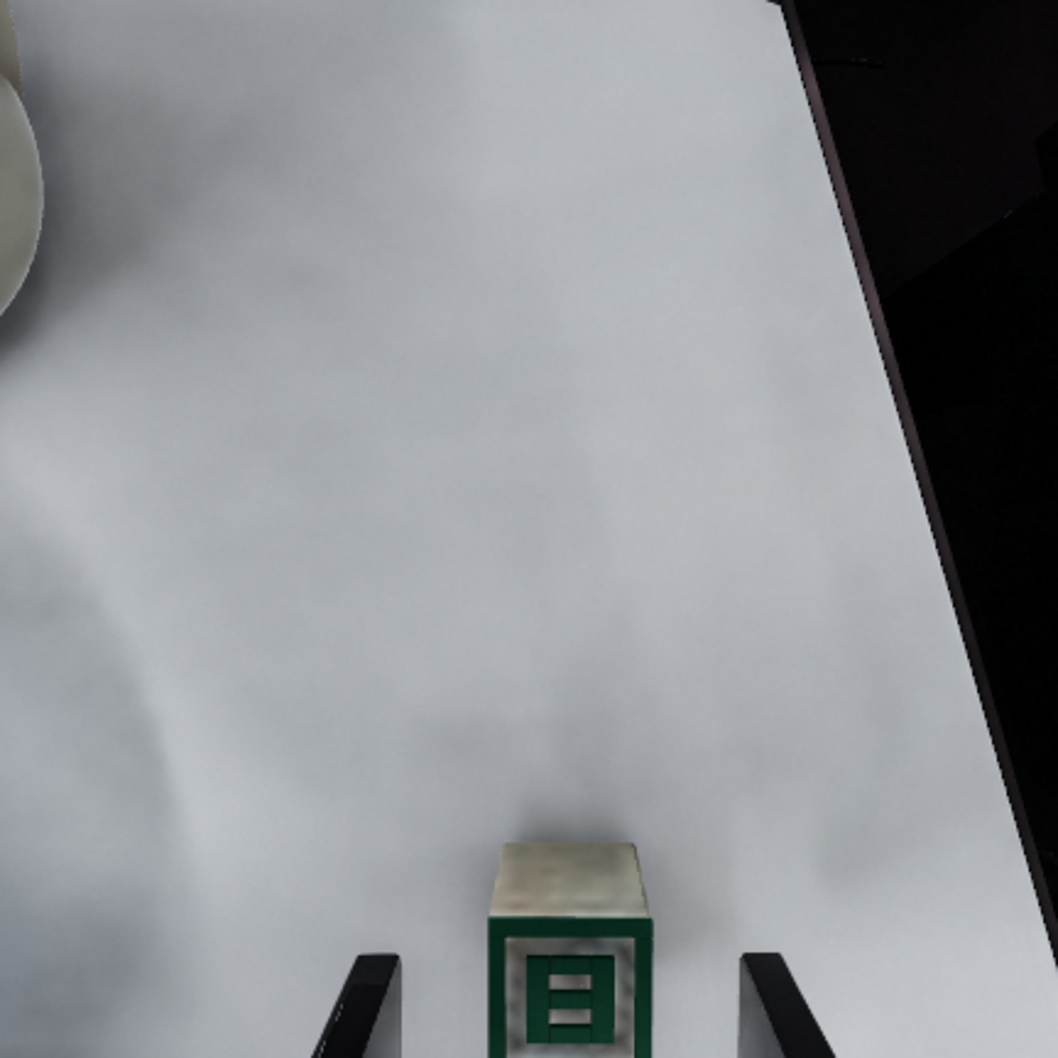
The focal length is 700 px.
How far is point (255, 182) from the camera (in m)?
0.143
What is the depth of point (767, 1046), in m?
0.099
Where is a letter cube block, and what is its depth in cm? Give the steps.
Location: (576, 953)
Endpoints: (487, 950), (653, 950)
Size in the image = 653 - 487 = 166 px
Real size ≈ 2.8 cm
Distance = focal length × real size / size in the image = 700 × 2.8 / 166 = 11.8 cm
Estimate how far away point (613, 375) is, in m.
0.144
